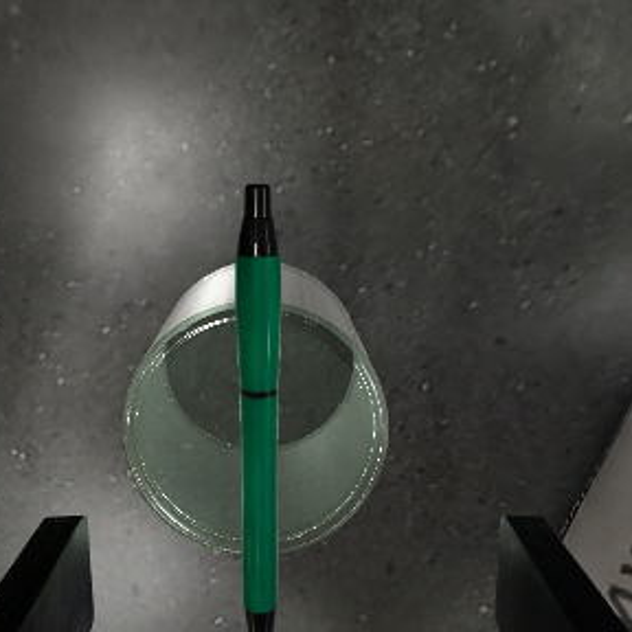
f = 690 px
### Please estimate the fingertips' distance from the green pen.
Approx. 54 millimetres.

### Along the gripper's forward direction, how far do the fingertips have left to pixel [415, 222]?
Approx. 157 millimetres.

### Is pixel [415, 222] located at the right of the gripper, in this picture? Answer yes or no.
Yes.

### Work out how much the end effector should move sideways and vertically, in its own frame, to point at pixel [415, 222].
51 millimetres right, then 49 millimetres up.

